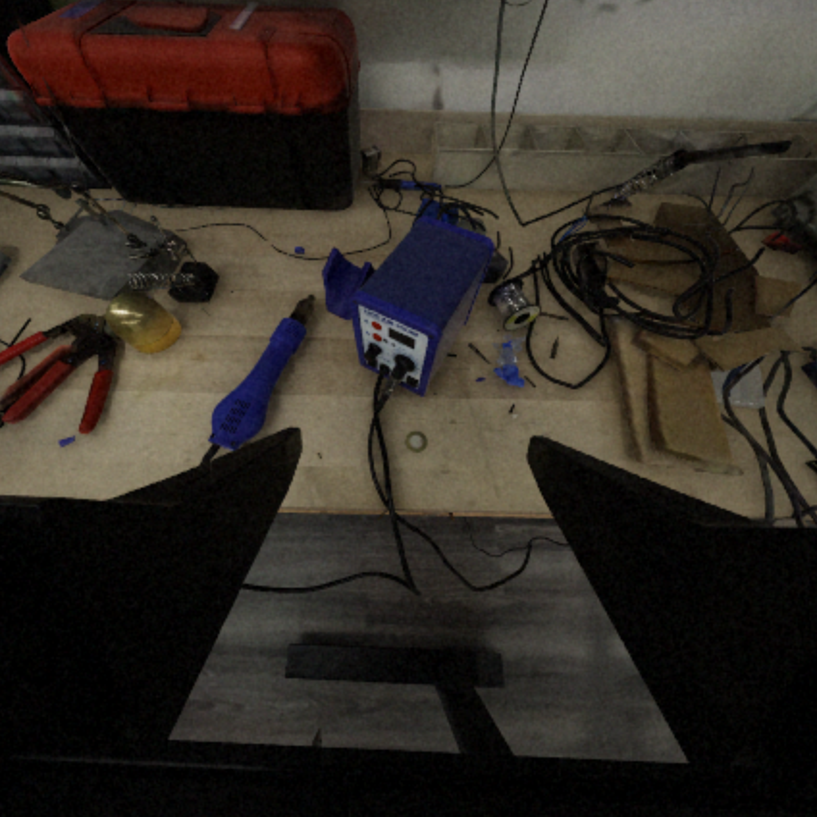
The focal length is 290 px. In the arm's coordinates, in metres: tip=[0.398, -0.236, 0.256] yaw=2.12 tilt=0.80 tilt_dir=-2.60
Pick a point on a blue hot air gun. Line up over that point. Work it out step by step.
Blue hot air gun: at (253, 395)
Spot straight below the gripper: (395, 500)
Offset right in the image ~ -0.170 m
Offset up in the image ~ 0.105 m
Image right, in the arm's axes = (cos(yaw), sin(yaw)) = (cos(2.12), sin(2.12)) = (-0.522, 0.853)
Image up, in the arm's axes = (-sin(yaw), cos(yaw)) = (-0.853, -0.522)
Move = offset right * image right + offset up * image up = -0.170 * (-0.522, 0.853) + 0.105 * (-0.853, -0.522) = (-0.001, -0.200) m
New position = tip + move = (0.398, -0.236) + (-0.001, -0.200) = (0.397, -0.436) m
Distance to move = sqrt((-0.001)**2 + (-0.200)**2) = 0.200 m
Lined up before moving (within 0.02 m)? 0.200 >= 0.02, so no
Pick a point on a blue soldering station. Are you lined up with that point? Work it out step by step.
Blue soldering station: at (434, 253)
Spot straight below the gripper: (395, 500)
Offset right in the image ~ 0.032 m
Offset up in the image ~ 0.232 m
Image right, in the arm's axes = (cos(yaw), sin(yaw)) = (cos(2.12), sin(2.12)) = (-0.522, 0.853)
Image up, in the arm's axes = (-sin(yaw), cos(yaw)) = (-0.853, -0.522)
Move = offset right * image right + offset up * image up = 0.032 * (-0.522, 0.853) + 0.232 * (-0.853, -0.522) = (-0.215, -0.094) m
New position = tip + move = (0.398, -0.236) + (-0.215, -0.094) = (0.183, -0.330) m
Distance to move = sqrt((-0.215)**2 + (-0.094)**2) = 0.235 m
Lined up (within 0.02 m)? 0.235 >= 0.02, so no
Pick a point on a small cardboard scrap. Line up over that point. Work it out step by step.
Small cardboard scrap: at (663, 347)
Spot straight below the gripper: (395, 500)
Offset right in the image ~ 0.351 m
Offset up in the image ~ 0.197 m
Image right, in the arm's axes = (cos(yaw), sin(yaw)) = (cos(2.12), sin(2.12)) = (-0.522, 0.853)
Image up, in the arm's axes = (-sin(yaw), cos(yaw)) = (-0.853, -0.522)
Move = offset right * image right + offset up * image up = 0.351 * (-0.522, 0.853) + 0.197 * (-0.853, -0.522) = (-0.351, 0.197) m
New position = tip + move = (0.398, -0.236) + (-0.351, 0.197) = (0.047, -0.039) m
Distance to move = sqrt((-0.351)**2 + 0.197**2) = 0.403 m
Lined up before moving (within 0.02 m)? 0.403 >= 0.02, so no
